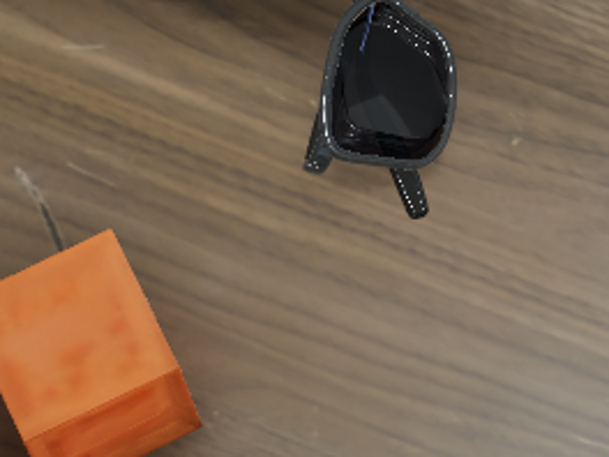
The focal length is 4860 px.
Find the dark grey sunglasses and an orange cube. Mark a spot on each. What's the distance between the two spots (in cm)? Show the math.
Dark grey sunglasses: at (397, 95), depth ≈ 159.7 cm
Orange cube: at (61, 354), depth ≈ 153.2 cm
Gap across the image ≈ 13.1 cm
Depth gap = 159.7 - 153.2 = 6.5 cm
Total distance = √(gap across the image² + depth gap²) = √(13.1² + 6.5²) = 14.6 cm
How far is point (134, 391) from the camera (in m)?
1.53
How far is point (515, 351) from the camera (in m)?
1.58
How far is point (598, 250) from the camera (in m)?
1.59
